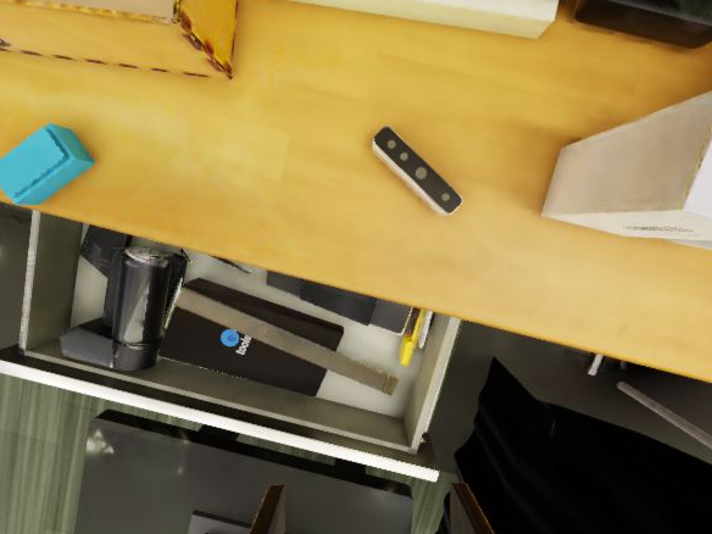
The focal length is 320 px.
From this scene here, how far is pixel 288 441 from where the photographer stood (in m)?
0.387

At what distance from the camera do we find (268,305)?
1.388 ft

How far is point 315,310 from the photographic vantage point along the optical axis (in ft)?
1.459

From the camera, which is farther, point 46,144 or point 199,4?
point 46,144

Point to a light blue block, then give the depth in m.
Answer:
(51, 159), 0.244 m

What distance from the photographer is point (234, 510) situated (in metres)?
0.524

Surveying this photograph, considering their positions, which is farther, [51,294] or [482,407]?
[482,407]

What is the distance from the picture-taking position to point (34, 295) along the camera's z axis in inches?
15.46

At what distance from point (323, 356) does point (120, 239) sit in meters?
0.307

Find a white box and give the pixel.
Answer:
(623, 172)

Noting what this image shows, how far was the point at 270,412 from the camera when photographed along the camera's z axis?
0.403 m

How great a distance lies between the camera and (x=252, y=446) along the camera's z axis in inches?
20.93

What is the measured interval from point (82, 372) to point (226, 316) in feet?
0.612

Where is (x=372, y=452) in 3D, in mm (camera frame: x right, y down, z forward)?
(18, 223, 388)

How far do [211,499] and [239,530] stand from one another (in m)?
0.068

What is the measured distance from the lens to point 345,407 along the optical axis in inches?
17.87

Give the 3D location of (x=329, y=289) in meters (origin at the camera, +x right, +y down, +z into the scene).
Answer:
(-0.035, 0.029, 0.415)

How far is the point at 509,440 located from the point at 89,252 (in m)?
1.171
